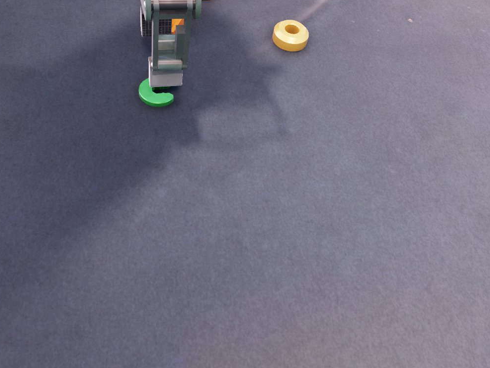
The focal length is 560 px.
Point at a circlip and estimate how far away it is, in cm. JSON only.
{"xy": [148, 97], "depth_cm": 35.4}
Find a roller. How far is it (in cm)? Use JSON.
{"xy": [288, 40], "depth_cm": 39.6}
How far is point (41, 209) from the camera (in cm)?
30.0
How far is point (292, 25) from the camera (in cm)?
40.6
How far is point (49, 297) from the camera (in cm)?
27.1
